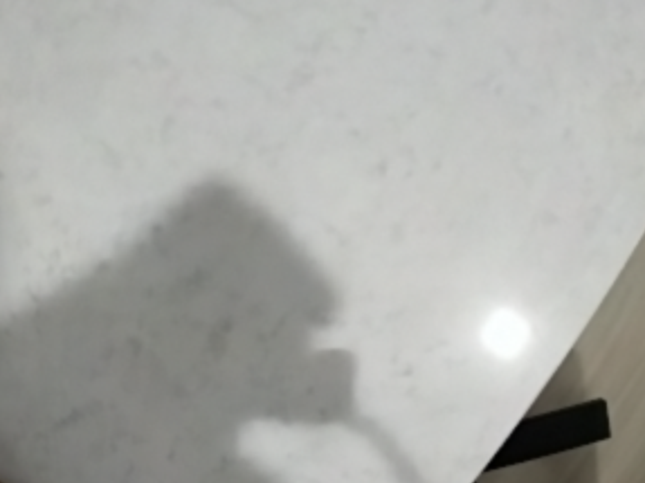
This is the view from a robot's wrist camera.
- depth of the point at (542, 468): 123.8 cm.
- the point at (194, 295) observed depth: 31.1 cm.
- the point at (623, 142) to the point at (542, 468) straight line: 108.4 cm.
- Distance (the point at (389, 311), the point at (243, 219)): 7.7 cm.
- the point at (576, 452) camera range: 123.6 cm.
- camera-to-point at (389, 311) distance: 30.8 cm.
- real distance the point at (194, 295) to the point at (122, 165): 6.9 cm.
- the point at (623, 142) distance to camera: 30.3 cm.
